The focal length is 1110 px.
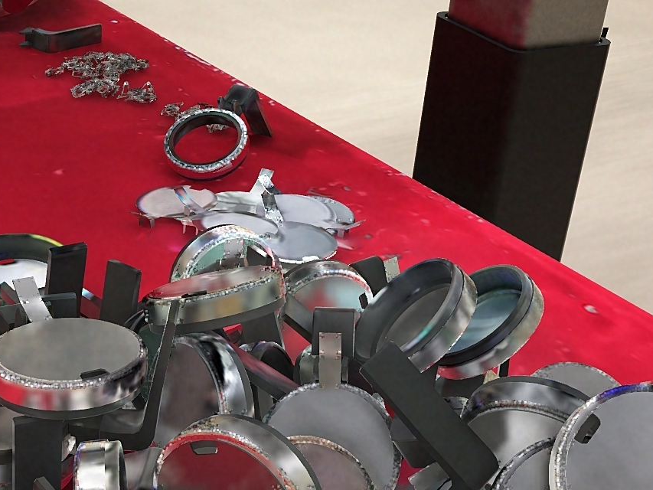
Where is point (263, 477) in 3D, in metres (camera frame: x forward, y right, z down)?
(0.388, -0.022, 0.082)

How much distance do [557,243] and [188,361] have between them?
0.840 m

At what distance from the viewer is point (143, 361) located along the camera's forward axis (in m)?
0.476

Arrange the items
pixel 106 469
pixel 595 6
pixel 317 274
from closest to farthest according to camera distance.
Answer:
pixel 106 469 → pixel 317 274 → pixel 595 6

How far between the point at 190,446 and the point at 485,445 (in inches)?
4.88

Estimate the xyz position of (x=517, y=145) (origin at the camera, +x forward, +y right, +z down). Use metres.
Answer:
(1.155, 0.200, -0.104)

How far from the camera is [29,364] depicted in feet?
1.518

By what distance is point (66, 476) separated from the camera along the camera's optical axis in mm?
511

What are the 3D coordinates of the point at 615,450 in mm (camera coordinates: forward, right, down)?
(394, 104, 74)

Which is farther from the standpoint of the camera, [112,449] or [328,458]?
[328,458]

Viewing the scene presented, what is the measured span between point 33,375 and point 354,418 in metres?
0.145

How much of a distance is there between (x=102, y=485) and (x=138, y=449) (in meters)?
0.083

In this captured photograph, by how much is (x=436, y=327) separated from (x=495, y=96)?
2.199 ft

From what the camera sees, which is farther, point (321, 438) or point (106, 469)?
point (321, 438)

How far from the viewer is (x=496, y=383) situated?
44.9 centimetres

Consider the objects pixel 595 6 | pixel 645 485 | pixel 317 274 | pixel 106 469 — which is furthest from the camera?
pixel 595 6

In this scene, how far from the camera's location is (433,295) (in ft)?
1.809

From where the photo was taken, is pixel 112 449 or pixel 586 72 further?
pixel 586 72

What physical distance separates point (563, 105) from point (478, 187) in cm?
12.4

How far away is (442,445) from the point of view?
1.447 ft

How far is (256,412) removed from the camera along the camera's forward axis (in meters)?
0.534

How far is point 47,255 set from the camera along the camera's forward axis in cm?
69.4

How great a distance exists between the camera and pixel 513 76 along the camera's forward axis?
1112 millimetres
